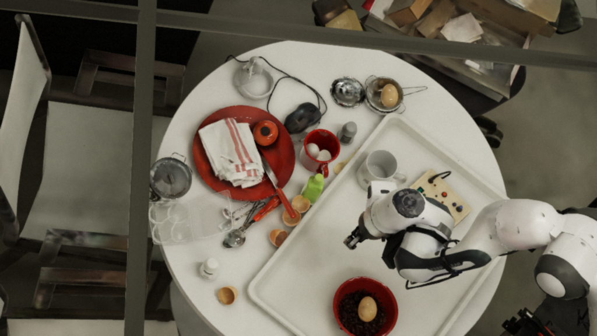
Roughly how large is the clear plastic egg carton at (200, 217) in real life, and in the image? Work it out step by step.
True span ≈ 20.6 cm
Endpoints: (150, 225), (233, 212)
Apparent span = √((233 - 150)² + (225 - 212)²) = 84 px
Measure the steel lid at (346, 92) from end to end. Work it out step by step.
True span ≈ 9.2 cm
Endpoints: (329, 92), (364, 92)
Apparent span = 364 - 329 = 35 px
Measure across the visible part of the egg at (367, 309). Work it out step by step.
True span ≈ 6.2 cm
Endpoints: (367, 296), (367, 321)
Apparent span = 321 - 296 = 25 px
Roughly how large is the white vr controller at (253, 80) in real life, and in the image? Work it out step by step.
True span ≈ 9.9 cm
Endpoints: (243, 65), (265, 98)
Apparent span = √((265 - 243)² + (98 - 65)²) = 40 px
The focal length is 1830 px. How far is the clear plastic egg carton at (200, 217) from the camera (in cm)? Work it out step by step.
Distance from the camera = focal length × true span / apparent span = 1830 × 20.6 / 84 = 448.8 cm
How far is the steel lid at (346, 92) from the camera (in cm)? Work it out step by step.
Distance from the camera = focal length × true span / apparent span = 1830 × 9.2 / 35 = 481.0 cm
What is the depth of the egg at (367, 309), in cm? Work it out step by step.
Distance from the camera = focal length × true span / apparent span = 1830 × 6.2 / 25 = 453.8 cm
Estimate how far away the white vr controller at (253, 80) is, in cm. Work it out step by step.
Distance from the camera = focal length × true span / apparent span = 1830 × 9.9 / 40 = 452.9 cm
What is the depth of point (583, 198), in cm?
555.1
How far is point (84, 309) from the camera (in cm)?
464.4
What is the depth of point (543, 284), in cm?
377.4
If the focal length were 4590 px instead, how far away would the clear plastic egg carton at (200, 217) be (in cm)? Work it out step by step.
Distance from the camera = focal length × true span / apparent span = 4590 × 20.6 / 84 = 1125.6 cm
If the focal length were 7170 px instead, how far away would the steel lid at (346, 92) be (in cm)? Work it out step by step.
Distance from the camera = focal length × true span / apparent span = 7170 × 9.2 / 35 = 1884.7 cm
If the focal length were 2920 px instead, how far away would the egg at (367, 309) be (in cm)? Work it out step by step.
Distance from the camera = focal length × true span / apparent span = 2920 × 6.2 / 25 = 724.2 cm
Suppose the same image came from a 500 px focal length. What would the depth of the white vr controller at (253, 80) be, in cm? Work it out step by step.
Distance from the camera = focal length × true span / apparent span = 500 × 9.9 / 40 = 123.8 cm
